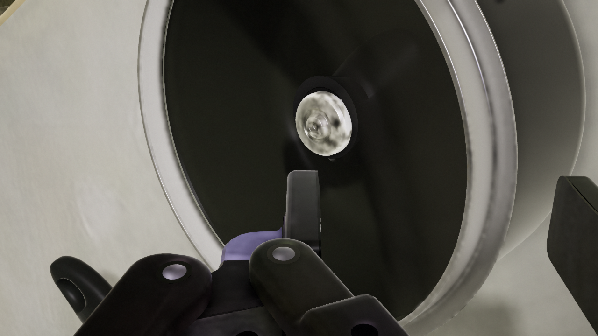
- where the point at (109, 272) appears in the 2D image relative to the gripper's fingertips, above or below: below
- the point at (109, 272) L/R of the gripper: left
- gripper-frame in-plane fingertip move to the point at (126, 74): left: 13.7 centimeters / down: 3.6 centimeters
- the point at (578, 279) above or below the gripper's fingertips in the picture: below
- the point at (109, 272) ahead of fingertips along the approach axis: 27.1 centimeters
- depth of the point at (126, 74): 40.7 centimeters
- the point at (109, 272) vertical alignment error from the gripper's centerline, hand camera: down: 19.0 centimeters
